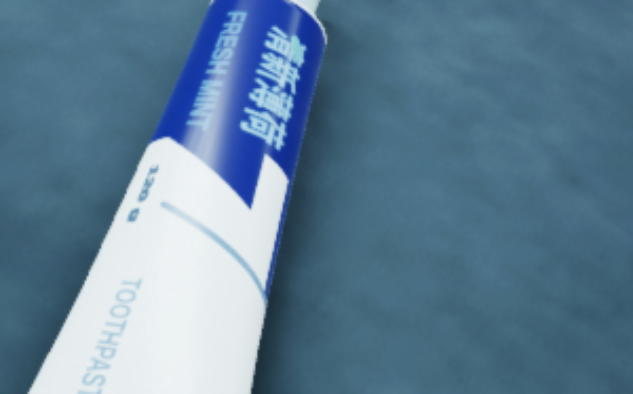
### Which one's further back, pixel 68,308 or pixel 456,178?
pixel 456,178

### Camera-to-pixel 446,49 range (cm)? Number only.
28.5

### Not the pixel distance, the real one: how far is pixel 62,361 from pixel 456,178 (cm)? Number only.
12.0

